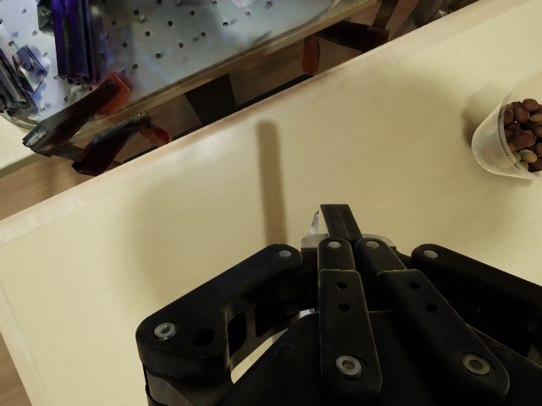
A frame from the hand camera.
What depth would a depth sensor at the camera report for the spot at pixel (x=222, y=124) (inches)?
12.9 inches
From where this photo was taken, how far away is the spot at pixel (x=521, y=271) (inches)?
12.7 inches
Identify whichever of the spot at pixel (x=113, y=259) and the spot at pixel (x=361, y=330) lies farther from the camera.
the spot at pixel (x=113, y=259)
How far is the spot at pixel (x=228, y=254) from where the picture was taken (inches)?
12.6 inches
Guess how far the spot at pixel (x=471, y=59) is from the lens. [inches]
13.2 inches
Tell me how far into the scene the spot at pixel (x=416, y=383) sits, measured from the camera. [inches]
3.0 inches
